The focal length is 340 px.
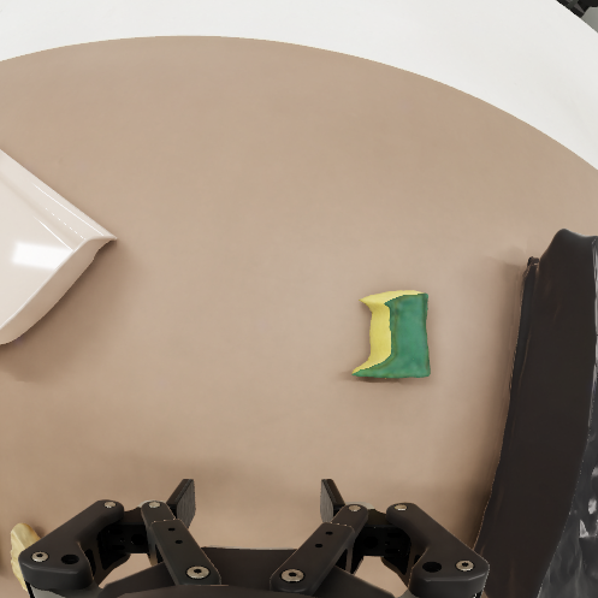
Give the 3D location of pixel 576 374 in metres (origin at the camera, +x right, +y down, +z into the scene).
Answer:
(0.204, 0.050, 0.183)

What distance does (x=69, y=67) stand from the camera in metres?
0.27

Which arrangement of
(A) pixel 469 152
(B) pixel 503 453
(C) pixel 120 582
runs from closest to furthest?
(C) pixel 120 582 < (B) pixel 503 453 < (A) pixel 469 152

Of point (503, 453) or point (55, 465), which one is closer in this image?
point (55, 465)

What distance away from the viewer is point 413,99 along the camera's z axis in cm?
30.9

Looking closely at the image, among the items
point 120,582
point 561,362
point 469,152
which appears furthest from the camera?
point 469,152

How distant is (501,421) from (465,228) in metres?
0.18

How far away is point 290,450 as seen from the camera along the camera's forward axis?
9.17 inches

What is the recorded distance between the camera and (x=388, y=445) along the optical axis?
0.24m

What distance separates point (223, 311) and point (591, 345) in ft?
0.90

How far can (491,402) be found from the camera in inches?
10.28

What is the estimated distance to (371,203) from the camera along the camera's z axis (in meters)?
0.28

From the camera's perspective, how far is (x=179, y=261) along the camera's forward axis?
9.71 inches

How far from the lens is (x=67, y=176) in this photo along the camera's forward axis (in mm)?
247

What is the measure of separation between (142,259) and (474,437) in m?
0.32

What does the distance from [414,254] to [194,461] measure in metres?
0.24

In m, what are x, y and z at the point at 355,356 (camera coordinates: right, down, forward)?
(0.043, 0.044, 0.252)

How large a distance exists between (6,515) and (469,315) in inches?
18.64

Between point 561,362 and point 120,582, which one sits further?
point 561,362

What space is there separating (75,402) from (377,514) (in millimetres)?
233

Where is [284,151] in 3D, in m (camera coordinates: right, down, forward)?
(-0.011, -0.129, 0.275)

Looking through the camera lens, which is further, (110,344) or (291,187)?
(291,187)

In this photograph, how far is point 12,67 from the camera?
261 mm
